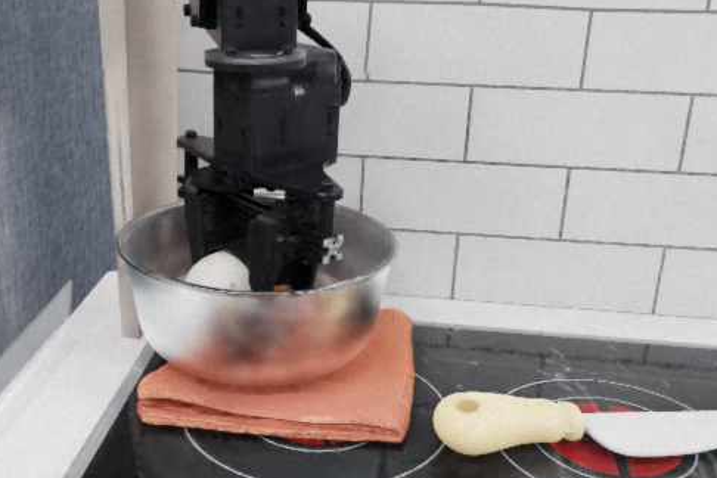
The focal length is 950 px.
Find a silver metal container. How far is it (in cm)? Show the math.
Position in the image: (235, 347)
Edge pixels: (132, 292), (381, 296)
Span in pixels = √((381 − 132)² + (296 − 292)²) = 249 px
True span ≈ 10.1 cm
Distance = focal length × true span / span in pixels = 950 × 10.1 / 249 = 38.5 cm
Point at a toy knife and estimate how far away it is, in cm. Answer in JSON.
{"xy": [465, 416], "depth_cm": 34.2}
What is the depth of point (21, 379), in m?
0.41
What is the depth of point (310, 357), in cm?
37.1
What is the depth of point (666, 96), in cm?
43.4
